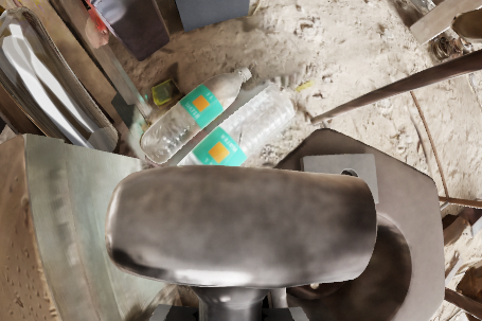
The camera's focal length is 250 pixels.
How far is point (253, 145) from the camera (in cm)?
41.4
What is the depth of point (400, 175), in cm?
11.7
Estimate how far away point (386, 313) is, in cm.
12.4
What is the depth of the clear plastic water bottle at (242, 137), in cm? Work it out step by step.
Real span ≈ 7.2 cm
Opposite edges: (225, 119), (254, 151)
Span in pixels = sqrt((254 - 225)^2 + (151 - 119)^2) = 43 px
Depth = focal length * real span / span in pixels = 250 * 7.2 / 43 = 41.9 cm
